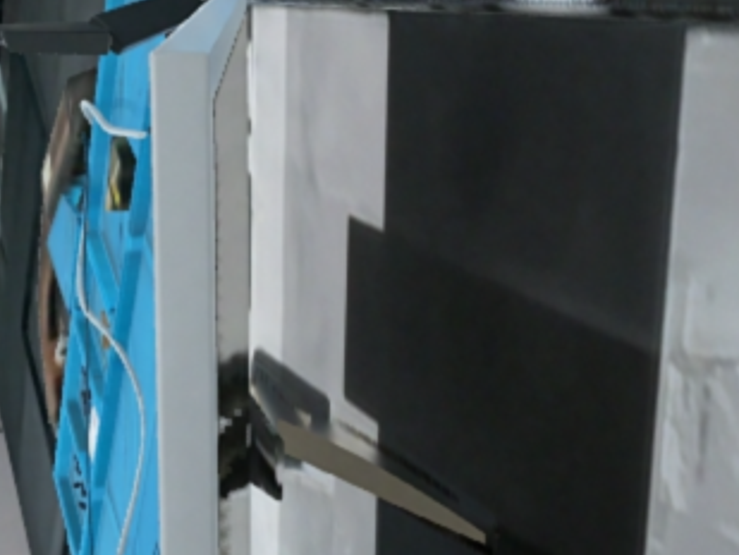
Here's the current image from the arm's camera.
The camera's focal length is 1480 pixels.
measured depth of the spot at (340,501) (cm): 28.6
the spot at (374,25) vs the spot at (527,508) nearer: spot at (527,508)
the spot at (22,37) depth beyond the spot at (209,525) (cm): 19.0
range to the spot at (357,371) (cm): 27.4
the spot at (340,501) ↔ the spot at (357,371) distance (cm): 2.8
